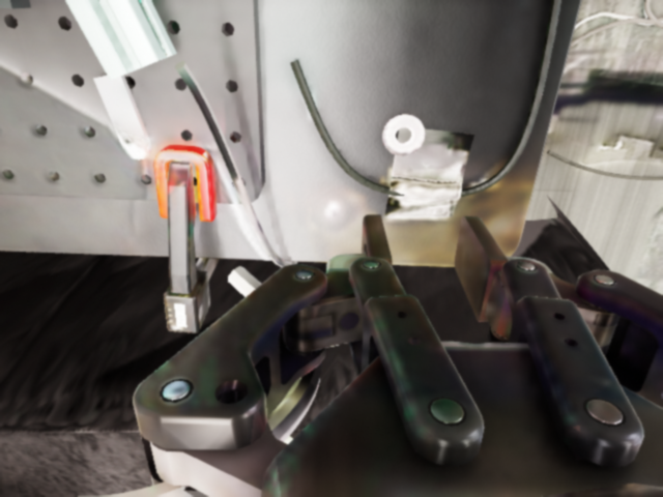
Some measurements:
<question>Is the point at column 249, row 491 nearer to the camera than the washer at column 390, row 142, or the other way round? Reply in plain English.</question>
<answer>For the washer at column 390, row 142 versus the point at column 249, row 491, closer to the camera is the point at column 249, row 491.</answer>
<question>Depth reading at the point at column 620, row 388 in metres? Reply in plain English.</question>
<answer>The point at column 620, row 388 appears at a camera distance of 0.080 m.</answer>
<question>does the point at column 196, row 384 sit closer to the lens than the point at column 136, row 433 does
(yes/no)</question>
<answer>Yes</answer>
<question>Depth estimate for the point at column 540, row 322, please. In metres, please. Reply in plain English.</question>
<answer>In camera coordinates, the point at column 540, row 322 has a depth of 0.097 m.</answer>
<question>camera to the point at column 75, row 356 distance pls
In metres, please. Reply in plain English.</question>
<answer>The point at column 75, row 356 lies at roughly 0.387 m from the camera.</answer>
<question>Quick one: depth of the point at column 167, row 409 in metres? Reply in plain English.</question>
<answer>The estimated depth of the point at column 167, row 409 from the camera is 0.080 m.</answer>
